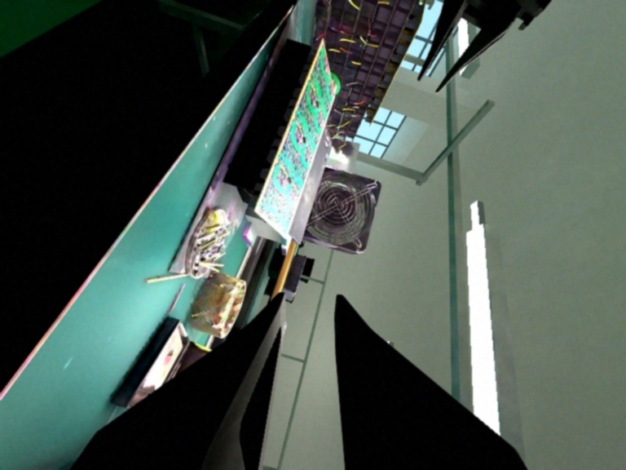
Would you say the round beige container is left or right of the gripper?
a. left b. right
a
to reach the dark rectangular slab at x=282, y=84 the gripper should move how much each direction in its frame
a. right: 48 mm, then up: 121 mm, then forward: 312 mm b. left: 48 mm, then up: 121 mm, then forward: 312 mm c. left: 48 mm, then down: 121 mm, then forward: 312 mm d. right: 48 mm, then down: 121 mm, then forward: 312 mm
b
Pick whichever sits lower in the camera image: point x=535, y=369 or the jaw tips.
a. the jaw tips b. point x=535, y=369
b
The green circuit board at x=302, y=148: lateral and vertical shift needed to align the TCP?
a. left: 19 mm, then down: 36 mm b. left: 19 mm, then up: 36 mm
b
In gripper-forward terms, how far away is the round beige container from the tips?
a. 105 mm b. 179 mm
b
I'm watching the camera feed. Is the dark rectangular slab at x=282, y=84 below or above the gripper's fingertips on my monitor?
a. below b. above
b
